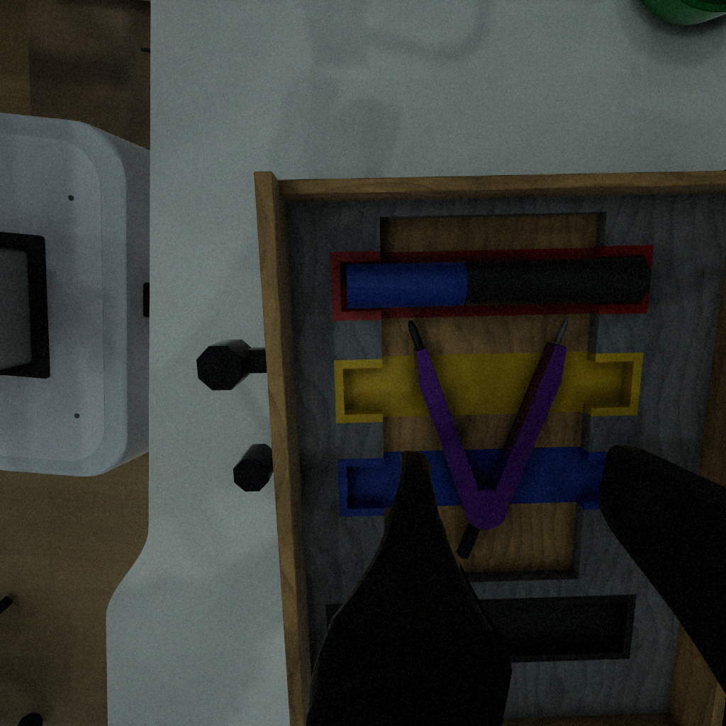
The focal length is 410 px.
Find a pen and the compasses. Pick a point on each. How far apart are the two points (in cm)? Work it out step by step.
Pen: pixel (539, 281), depth ≈ 13.0 cm
Compasses: pixel (490, 503), depth ≈ 15.0 cm
Difference across the image ≈ 7.7 cm
Depth difference = 15.0 - 13.0 = 2.0 cm
Straight-line distance = √(difference across the image² + depth difference²) = √(7.7² + 2.0²) = 8.0 cm
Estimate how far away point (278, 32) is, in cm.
19.8
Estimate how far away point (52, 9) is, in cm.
84.5
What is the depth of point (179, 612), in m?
0.252
